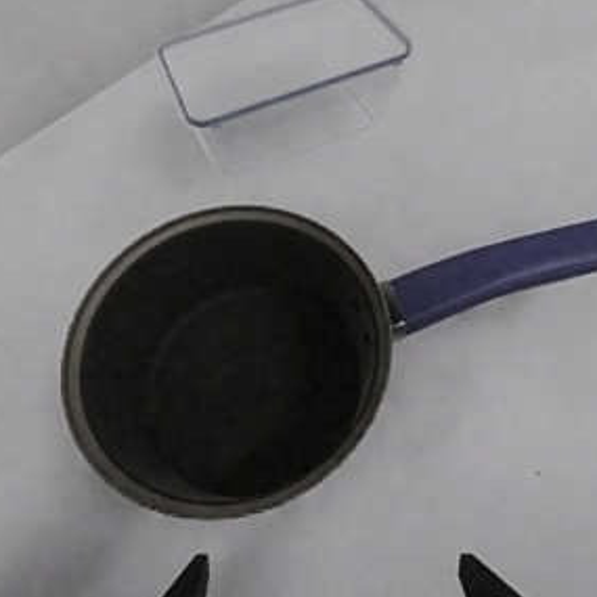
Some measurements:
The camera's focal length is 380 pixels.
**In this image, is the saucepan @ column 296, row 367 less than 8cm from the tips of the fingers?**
No.

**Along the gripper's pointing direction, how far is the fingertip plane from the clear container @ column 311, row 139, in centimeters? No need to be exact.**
28cm.

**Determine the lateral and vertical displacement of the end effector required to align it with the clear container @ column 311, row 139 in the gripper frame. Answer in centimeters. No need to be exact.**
1cm right, 19cm up.

